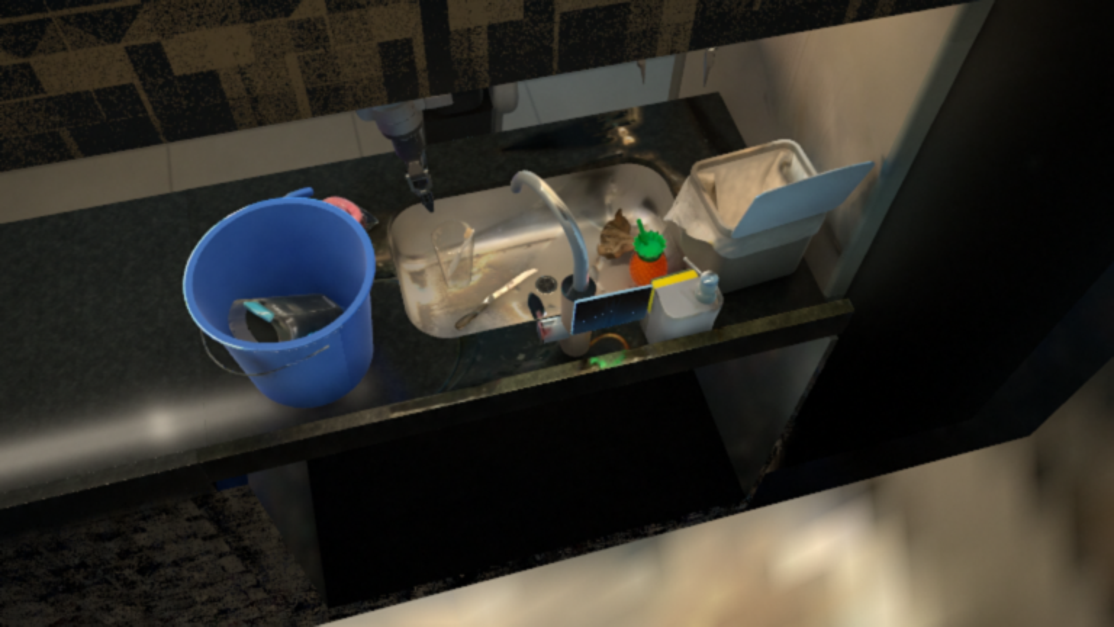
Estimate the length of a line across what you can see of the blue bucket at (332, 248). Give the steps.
Physical size: about 34.2 cm
Opposite edges: (255, 203), (322, 404)
Size in pixels = sqrt((322 - 255)^2 + (404 - 203)^2) = 212 px
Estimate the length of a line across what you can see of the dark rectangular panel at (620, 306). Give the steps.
Physical size: about 11.8 cm
Opposite edges: (573, 318), (649, 300)
Size in pixels = sqrt((649 - 573)^2 + (318 - 300)^2) = 78 px
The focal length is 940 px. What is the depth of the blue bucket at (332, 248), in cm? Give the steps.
Distance from the camera = focal length * physical size / size in pixels = 940 * 34.2 / 212 = 151.6 cm
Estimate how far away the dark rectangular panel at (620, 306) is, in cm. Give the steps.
Distance from the camera = focal length * physical size / size in pixels = 940 * 11.8 / 78 = 142.2 cm
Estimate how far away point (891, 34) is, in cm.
134.5
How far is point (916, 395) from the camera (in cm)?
229.9
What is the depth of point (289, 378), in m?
1.458
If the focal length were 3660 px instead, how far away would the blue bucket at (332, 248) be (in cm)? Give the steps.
Distance from the camera = focal length * physical size / size in pixels = 3660 * 34.2 / 212 = 590.4 cm
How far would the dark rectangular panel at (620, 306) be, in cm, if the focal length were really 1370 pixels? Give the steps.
Distance from the camera = focal length * physical size / size in pixels = 1370 * 11.8 / 78 = 207.3 cm
